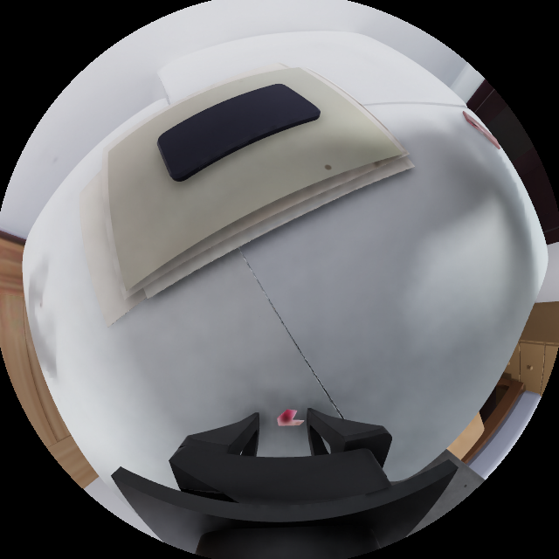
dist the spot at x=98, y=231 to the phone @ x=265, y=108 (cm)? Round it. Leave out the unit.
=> 19
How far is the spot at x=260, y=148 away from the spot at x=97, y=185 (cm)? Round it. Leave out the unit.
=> 20
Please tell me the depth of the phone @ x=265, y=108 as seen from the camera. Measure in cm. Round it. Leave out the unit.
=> 12
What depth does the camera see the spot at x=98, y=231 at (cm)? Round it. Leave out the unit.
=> 13
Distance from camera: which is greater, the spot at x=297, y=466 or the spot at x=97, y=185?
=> spot at x=97, y=185
